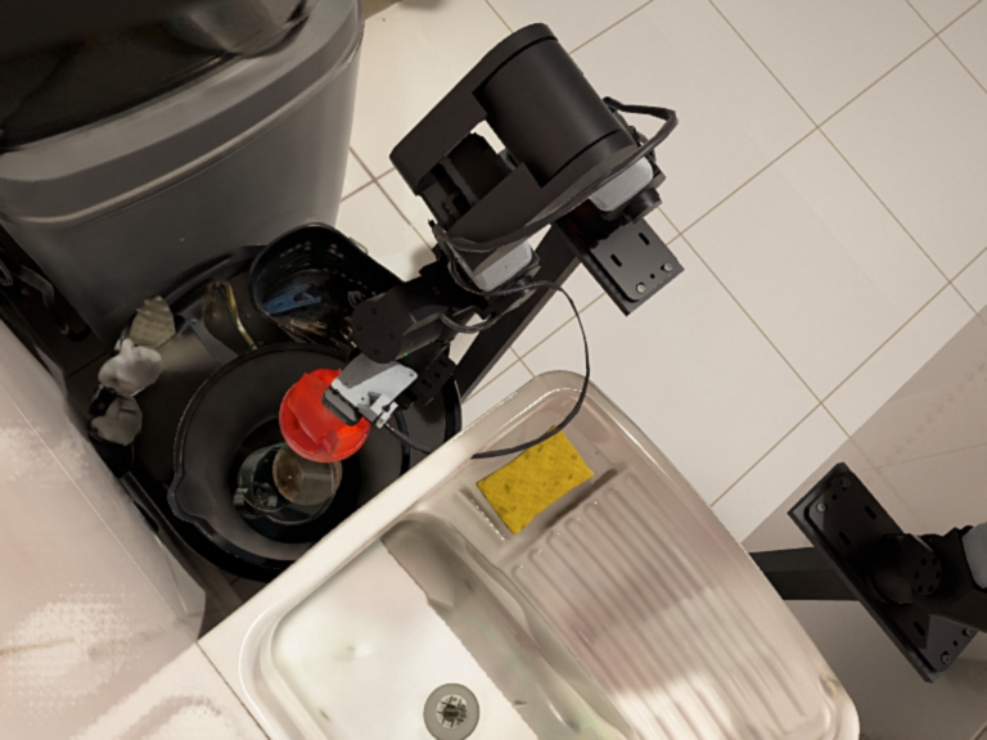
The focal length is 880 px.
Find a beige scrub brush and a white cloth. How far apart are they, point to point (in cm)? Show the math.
Beige scrub brush: pixel (147, 324), depth ≈ 116.6 cm
White cloth: pixel (122, 419), depth ≈ 110.2 cm
Difference across the image ≈ 12.3 cm
Depth difference = 116.6 - 110.2 = 6.4 cm
Straight-line distance = √(difference across the image² + depth difference²) = √(12.3² + 6.4²) = 13.9 cm
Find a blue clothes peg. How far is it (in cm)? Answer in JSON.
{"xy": [285, 298], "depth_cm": 127.3}
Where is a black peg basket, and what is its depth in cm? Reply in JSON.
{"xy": [284, 260], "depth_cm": 123.7}
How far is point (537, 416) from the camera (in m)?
0.899
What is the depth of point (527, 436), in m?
0.897
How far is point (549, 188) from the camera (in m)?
0.500
